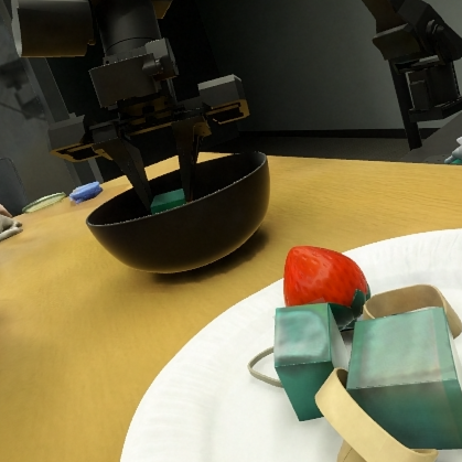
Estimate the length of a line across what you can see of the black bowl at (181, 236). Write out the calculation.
True size ≈ 14.4 cm
Edge pixels: (106, 249), (270, 188)
Size in the image = √((270 - 106)² + (249 - 188)²) = 175 px
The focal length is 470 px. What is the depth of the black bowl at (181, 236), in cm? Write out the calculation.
Distance from the camera = focal length · true size / size in the image = 470 · 14.4 / 175 = 38.7 cm
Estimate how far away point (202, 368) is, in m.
0.235
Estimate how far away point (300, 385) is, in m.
0.185
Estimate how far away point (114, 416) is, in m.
0.243
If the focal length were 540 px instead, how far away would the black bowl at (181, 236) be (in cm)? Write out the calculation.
Distance from the camera = focal length · true size / size in the image = 540 · 14.4 / 175 = 44.4 cm
